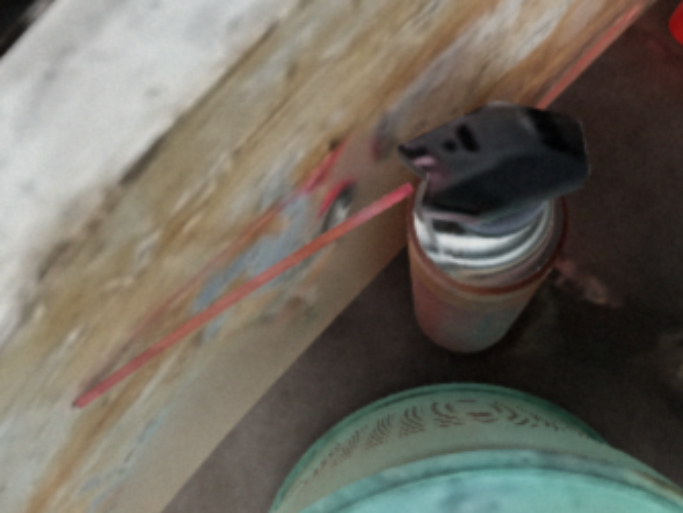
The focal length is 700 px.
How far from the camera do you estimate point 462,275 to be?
0.247 meters

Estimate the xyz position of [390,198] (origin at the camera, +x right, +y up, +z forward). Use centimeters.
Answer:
(1.4, 1.7, 20.2)

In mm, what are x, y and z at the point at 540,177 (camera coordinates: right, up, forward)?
(56, 24, 195)

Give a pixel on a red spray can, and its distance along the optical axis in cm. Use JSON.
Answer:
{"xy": [493, 253], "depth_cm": 23.5}

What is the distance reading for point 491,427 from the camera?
0.687 ft

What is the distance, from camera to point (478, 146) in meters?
0.200

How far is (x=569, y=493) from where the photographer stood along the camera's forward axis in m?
0.163

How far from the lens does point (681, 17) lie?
424mm

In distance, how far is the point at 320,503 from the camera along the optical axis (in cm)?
17.1

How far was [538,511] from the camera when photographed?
0.163 metres

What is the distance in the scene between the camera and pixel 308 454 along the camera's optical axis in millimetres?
403
